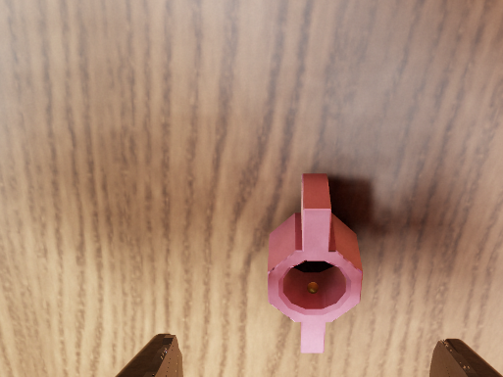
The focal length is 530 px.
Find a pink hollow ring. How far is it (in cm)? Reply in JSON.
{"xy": [319, 306], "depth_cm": 13.1}
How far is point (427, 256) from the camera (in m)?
0.141
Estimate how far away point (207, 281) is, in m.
0.145
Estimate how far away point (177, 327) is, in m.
0.155
